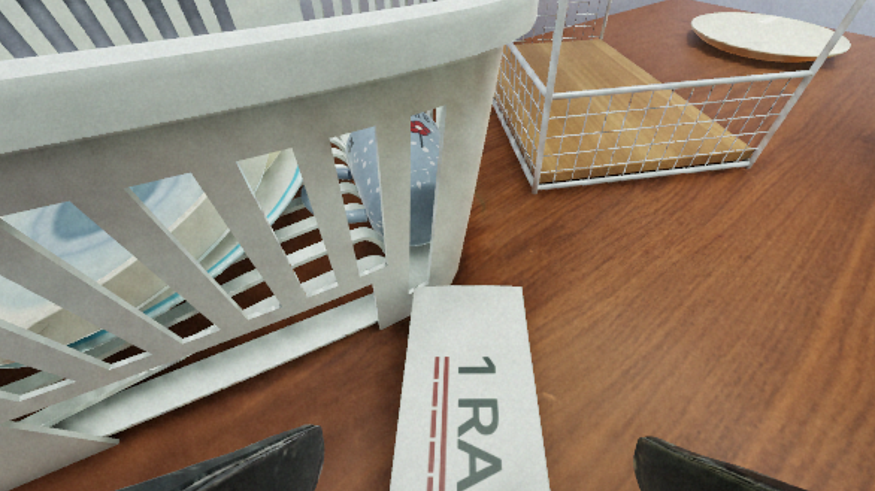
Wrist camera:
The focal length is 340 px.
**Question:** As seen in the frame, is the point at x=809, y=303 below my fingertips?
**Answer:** No.

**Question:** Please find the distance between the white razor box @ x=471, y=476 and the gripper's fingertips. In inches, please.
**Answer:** About 2.2 inches.

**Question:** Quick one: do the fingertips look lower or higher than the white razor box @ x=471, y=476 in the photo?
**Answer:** In the photo, the fingertips appear higher than the white razor box @ x=471, y=476.

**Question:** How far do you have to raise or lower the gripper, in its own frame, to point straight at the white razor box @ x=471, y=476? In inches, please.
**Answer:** In the gripper's own frame, the vertical correction needed to align with the white razor box @ x=471, y=476 is 2.0 inches down.

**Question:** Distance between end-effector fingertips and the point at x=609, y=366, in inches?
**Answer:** The point at x=609, y=366 is 5.0 inches away.

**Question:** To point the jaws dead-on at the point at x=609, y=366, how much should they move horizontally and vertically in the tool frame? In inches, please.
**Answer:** The sideways and vertical offset from the gripper's axis to the point at x=609, y=366 is 3.0 inches right and 2.4 inches down.

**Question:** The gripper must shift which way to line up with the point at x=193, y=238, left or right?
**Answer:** left

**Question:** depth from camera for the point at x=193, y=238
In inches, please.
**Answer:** The camera is 6.0 inches from the point at x=193, y=238.

